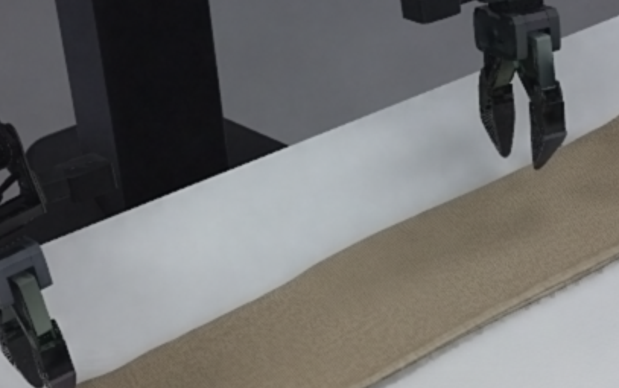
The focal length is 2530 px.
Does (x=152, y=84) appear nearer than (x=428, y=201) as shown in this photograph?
No

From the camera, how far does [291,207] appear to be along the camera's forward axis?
2655 millimetres

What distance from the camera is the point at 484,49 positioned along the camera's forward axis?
8.551 ft

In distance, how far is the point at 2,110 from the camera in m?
4.065

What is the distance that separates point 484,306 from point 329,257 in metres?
0.171

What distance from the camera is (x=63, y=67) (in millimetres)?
4139

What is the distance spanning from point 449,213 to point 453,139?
140 mm

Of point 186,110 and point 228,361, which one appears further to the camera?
point 186,110

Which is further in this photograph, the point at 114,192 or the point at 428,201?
the point at 114,192

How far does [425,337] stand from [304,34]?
173.9cm

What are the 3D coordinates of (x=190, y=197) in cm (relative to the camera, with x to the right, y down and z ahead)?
(-12.6, 0.3, 268.0)

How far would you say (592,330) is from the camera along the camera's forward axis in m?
2.481

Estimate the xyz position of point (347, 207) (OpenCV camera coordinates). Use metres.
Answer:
(0.040, 0.014, 2.648)

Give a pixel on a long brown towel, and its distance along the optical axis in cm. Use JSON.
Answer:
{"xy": [484, 242], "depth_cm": 257.6}

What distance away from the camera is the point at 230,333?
249.7 centimetres

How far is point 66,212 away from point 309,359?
1005mm

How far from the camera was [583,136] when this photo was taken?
105.66 inches

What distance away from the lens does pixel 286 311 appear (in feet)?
8.265
